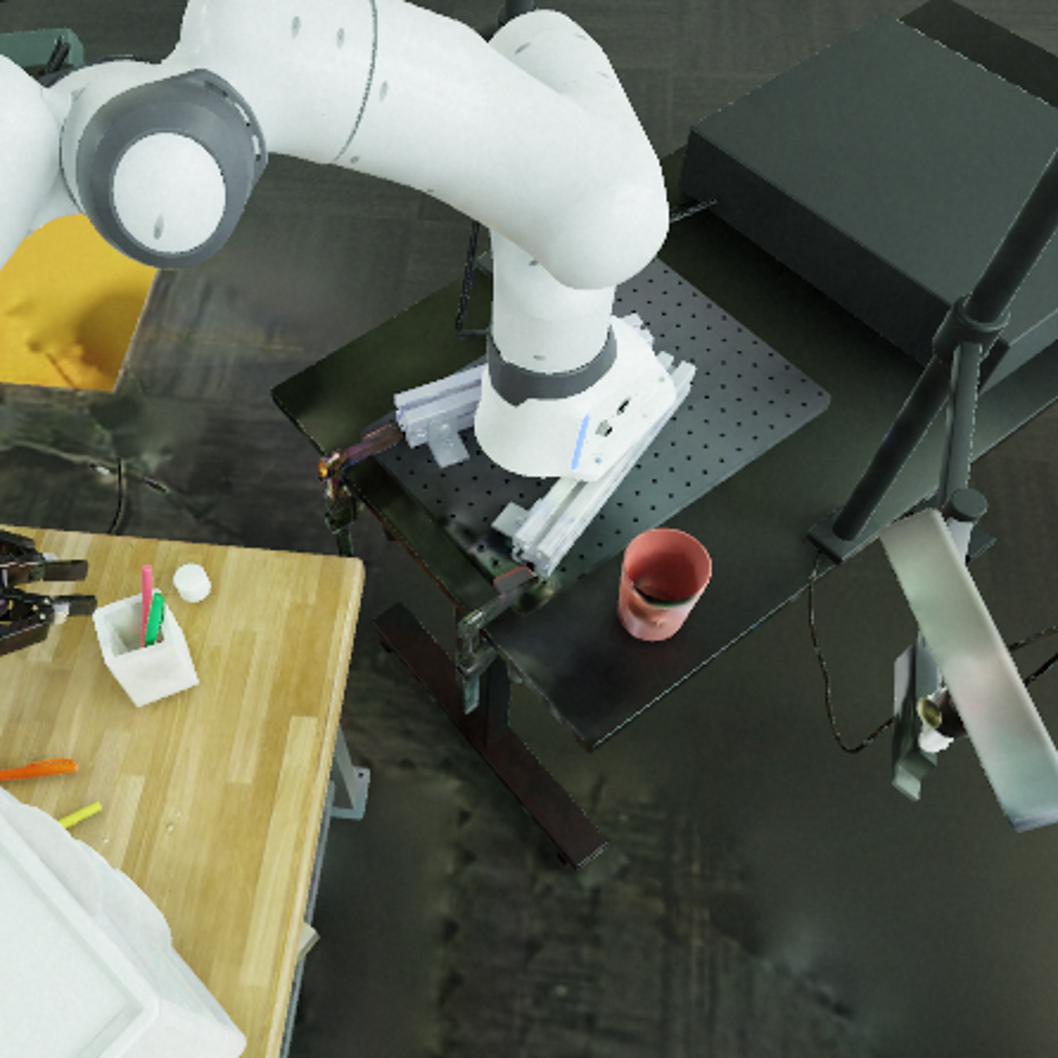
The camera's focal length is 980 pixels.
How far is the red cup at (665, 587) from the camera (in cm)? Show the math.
Physical size: about 11.0 cm
Opposite edges: (665, 529), (665, 638)
Size in pixels = 638 - 529 = 109 px
Depth = focal length * physical size / size in pixels = 980 * 11.0 / 109 = 98.9 cm
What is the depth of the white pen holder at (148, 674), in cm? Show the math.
Physical size: about 11.1 cm
Opposite edges: (125, 599), (163, 697)
Size in pixels = sqrt((163 - 125)^2 + (697 - 599)^2) = 105 px
Depth = focal length * physical size / size in pixels = 980 * 11.1 / 105 = 103.6 cm
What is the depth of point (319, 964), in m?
1.620
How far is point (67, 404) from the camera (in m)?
2.198
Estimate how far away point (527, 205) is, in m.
0.705
